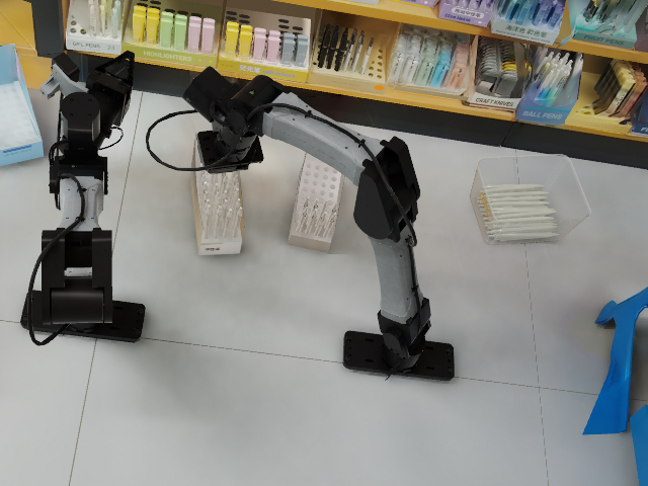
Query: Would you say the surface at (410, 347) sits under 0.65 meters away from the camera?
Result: no
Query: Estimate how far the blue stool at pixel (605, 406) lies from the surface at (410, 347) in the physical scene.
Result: around 0.40 meters
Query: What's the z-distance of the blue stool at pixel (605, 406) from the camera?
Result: around 1.72 meters
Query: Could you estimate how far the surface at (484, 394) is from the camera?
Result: around 1.70 meters
